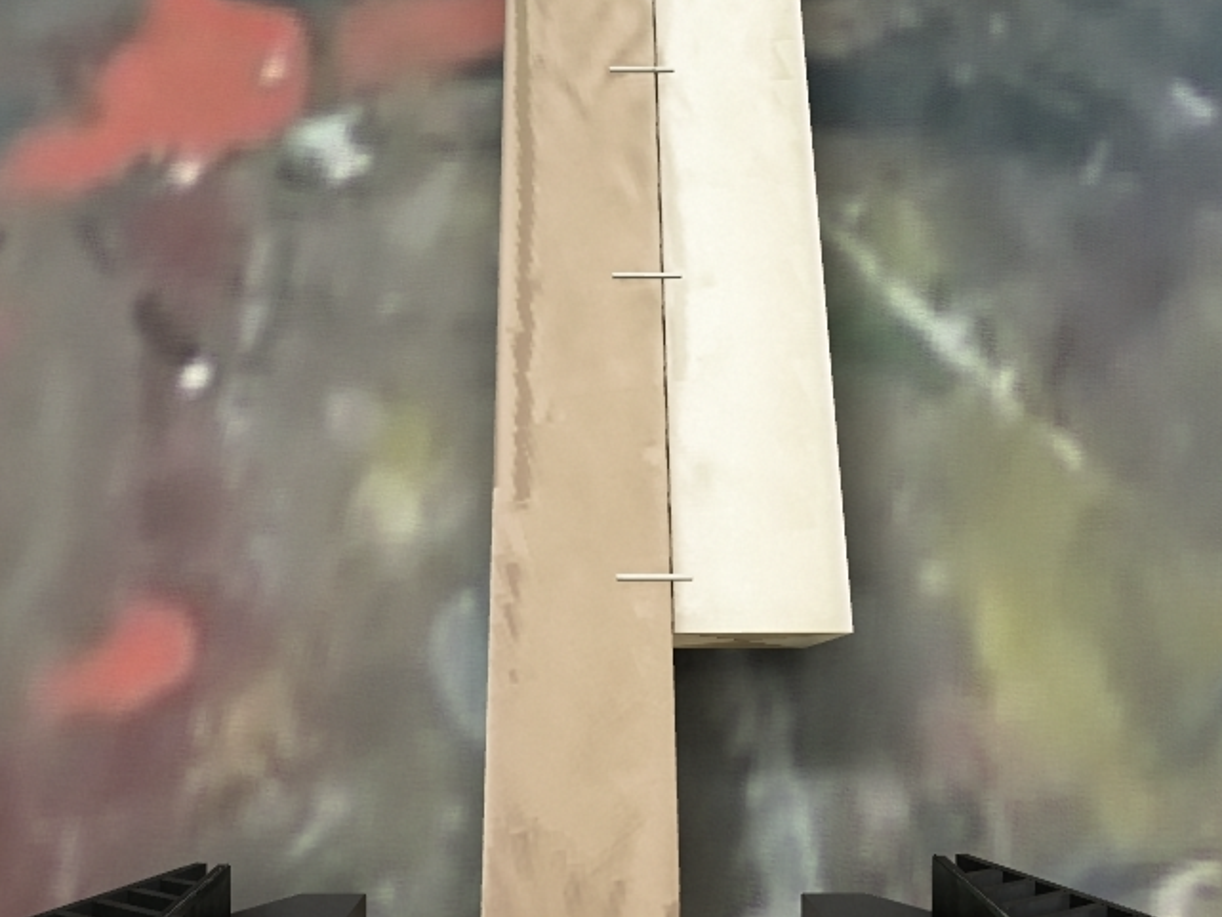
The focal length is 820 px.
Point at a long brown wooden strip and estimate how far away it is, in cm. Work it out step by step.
Position in the image: (620, 452)
Opposite edges: (491, 509), (842, 518)
Apparent size = sqrt((842 - 491)^2 + (518 - 509)^2) = 351 px
Physical size: about 4.9 cm
Distance from the camera = focal length * physical size / apparent size = 820 * 4.9 / 351 = 11.4 cm
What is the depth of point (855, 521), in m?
0.140
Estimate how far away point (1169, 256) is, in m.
0.153
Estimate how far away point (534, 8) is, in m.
0.136
